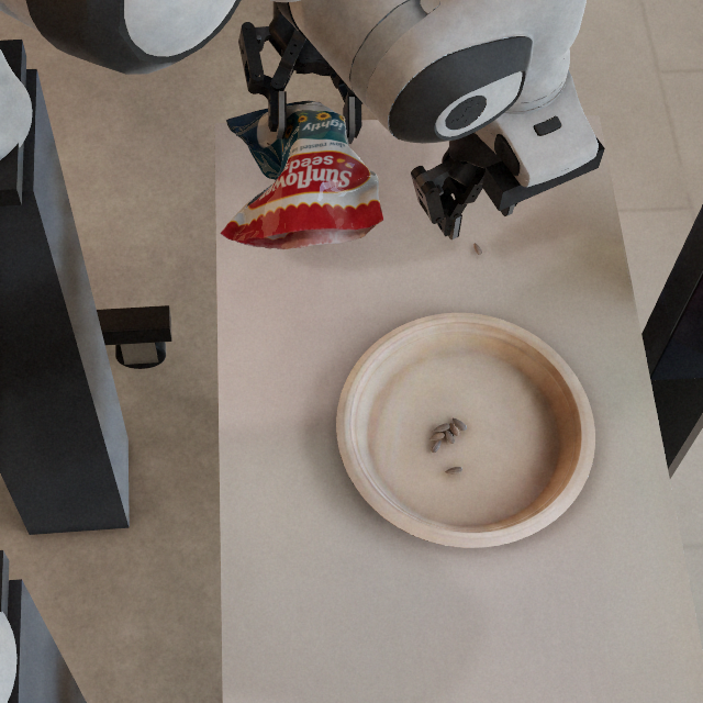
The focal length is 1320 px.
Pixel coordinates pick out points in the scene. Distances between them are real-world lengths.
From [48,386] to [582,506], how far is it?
656mm

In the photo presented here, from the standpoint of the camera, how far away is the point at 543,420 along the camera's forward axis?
115.9 cm

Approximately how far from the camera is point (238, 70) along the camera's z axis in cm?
229.4

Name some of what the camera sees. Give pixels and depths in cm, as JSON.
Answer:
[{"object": "beige plate", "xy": [531, 433], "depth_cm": 115.2}]

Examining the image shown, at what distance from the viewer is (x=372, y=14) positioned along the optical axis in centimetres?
87.1

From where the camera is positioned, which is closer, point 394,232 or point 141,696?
point 394,232

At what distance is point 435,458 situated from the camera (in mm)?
1134

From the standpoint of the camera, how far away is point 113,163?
2187mm

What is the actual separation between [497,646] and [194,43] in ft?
2.16

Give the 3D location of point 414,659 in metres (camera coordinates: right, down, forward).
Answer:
(0.050, 0.245, 1.051)

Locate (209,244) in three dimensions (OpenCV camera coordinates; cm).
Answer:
(-22.8, -17.2, 211.7)

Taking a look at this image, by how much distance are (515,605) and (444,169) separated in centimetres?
35.9

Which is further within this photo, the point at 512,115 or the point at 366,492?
the point at 366,492

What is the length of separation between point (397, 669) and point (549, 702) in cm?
12.3

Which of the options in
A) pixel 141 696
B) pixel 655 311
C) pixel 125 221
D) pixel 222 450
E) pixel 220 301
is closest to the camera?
pixel 222 450

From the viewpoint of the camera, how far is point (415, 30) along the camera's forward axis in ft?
2.82

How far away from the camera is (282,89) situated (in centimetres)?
117.1

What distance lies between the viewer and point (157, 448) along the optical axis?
1939 millimetres
